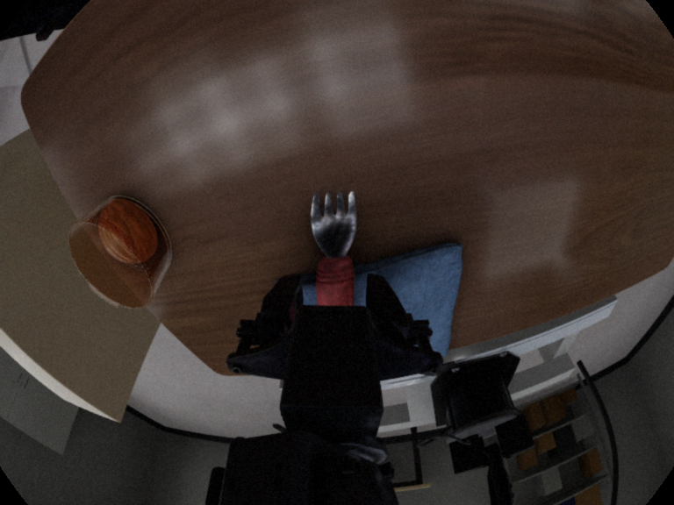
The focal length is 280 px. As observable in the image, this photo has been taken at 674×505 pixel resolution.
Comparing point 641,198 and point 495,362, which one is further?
point 495,362

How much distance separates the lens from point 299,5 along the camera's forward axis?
0.310ft

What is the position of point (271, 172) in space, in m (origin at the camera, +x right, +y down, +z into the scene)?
(-0.038, -0.047, 0.153)

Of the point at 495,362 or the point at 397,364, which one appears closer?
the point at 397,364

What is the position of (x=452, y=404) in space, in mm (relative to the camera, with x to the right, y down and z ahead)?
(159, 210, 316)

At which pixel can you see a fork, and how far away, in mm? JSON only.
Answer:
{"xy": [339, 267], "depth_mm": 173}

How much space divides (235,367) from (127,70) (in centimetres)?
17.9

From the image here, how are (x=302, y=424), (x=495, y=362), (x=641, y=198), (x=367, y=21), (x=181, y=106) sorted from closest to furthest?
1. (x=302, y=424)
2. (x=367, y=21)
3. (x=181, y=106)
4. (x=641, y=198)
5. (x=495, y=362)

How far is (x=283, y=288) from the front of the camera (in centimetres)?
14.9

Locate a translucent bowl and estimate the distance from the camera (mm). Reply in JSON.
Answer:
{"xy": [132, 286], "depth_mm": 189}

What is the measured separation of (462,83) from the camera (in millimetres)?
117

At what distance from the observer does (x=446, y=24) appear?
9.8 cm

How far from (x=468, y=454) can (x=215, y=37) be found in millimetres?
462

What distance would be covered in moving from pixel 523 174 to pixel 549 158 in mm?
25

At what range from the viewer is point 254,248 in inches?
7.42

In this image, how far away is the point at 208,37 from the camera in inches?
3.98

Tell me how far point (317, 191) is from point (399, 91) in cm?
7.5

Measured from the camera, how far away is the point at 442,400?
13.80 inches

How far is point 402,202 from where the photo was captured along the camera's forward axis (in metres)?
0.165
